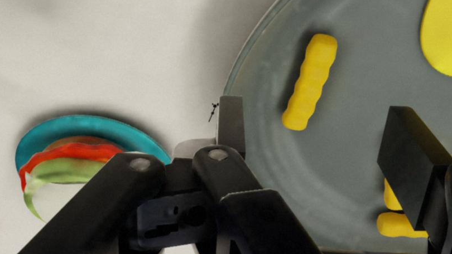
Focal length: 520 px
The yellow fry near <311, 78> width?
1.2 centimeters
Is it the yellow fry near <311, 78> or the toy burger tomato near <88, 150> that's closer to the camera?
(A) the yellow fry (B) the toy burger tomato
(A)
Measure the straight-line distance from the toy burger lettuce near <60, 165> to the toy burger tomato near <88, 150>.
1.8 centimeters
